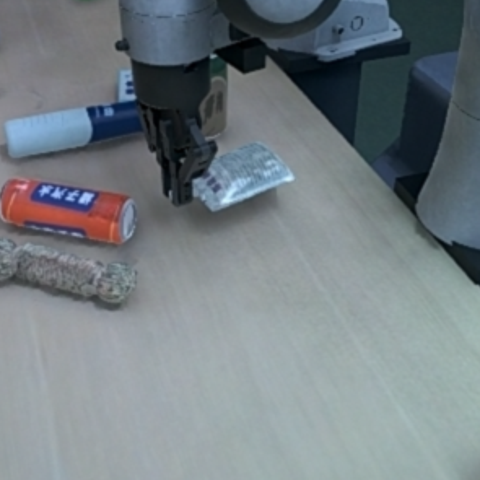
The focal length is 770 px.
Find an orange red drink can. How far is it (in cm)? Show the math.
Pixel: (88, 213)
Opposite edges: (63, 233), (71, 185)
Apparent size = √((71 - 63)² + (233 - 185)²) = 49 px
Actual size ≈ 5.2 cm
Distance from the camera = focal length · actual size / apparent size = 770 · 5.2 / 49 = 81.7 cm
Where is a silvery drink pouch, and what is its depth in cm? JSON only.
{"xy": [246, 165], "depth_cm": 82.9}
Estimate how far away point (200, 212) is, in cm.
87.7
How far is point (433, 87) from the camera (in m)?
1.085
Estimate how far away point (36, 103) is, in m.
1.103
